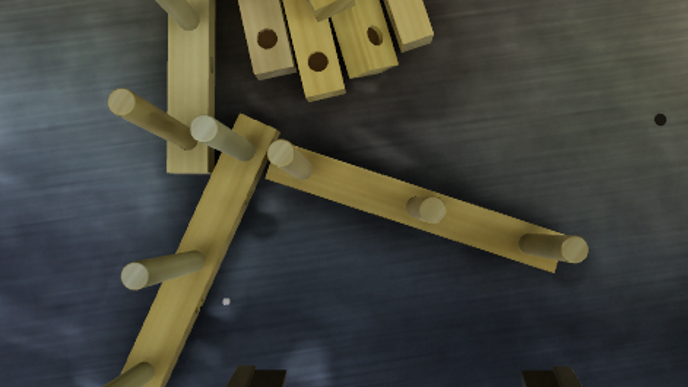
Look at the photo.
From where this photo was taken, how far away is pixel (523, 352)? Round it. Say it as you would aloud.
Fourteen inches

What depth does the camera see the finished peg rack near (330, 175) at? Round it. Say it as you would aloud.
Fourteen inches

In terms of depth, which comes first from the camera: pixel (617, 305) or pixel (154, 269)?
Pixel (154, 269)

What's the length of the vector from pixel (573, 343) to the finished peg rack near (330, 175)? Round it. Say it as you would aloud.
Five inches

What's the length of the vector from pixel (48, 189) to pixel (227, 123)? Round it. Say it as you would aloud.
Three inches

Tell me how far into the scene pixel (247, 151) sits, measured from the camera. Round it. Say it as you would aloud.
Thirteen inches

i need the depth for pixel (48, 189)
Round it. Say it as you would aloud.
Fifteen inches

How far from the camera would you say pixel (227, 123) is? Round it. Say it as you would aloud.
Fourteen inches

